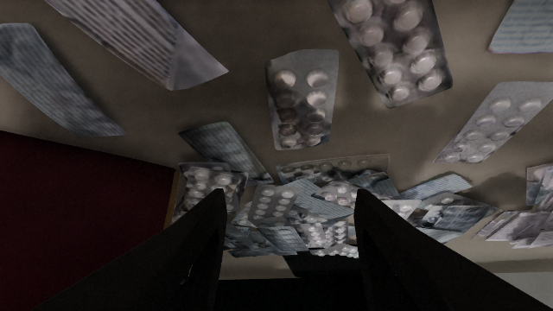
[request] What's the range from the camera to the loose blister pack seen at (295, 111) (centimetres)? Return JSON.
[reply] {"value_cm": 17.3}
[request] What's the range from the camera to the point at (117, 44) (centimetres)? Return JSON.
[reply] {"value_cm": 13.4}
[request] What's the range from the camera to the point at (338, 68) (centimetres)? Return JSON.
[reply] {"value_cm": 14.7}
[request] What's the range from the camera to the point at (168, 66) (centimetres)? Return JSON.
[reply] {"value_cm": 14.6}
